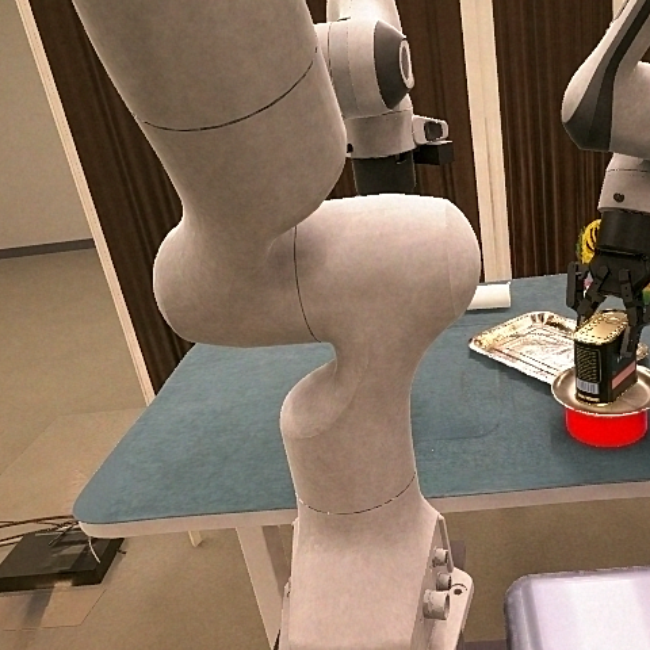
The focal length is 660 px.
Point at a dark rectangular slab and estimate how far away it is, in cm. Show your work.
Position in the image: (53, 570)
Edge pixels: (0, 563), (116, 554)
Span in the image = √((116 − 0)² + (563 − 554)²) = 116 px
True span ≈ 30.2 cm
Distance = focal length × true span ÷ span in the image = 660 × 30.2 ÷ 116 = 171.8 cm
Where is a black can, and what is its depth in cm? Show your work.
Position in the image: (593, 379)
Edge pixels: (602, 310), (606, 406)
Span in the image = √((606 − 602)² + (406 − 310)²) = 96 px
True span ≈ 12.7 cm
Distance = focal length × true span ÷ span in the image = 660 × 12.7 ÷ 96 = 87.3 cm
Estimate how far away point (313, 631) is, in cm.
53.2
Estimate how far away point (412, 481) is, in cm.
58.1
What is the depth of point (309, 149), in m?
0.371
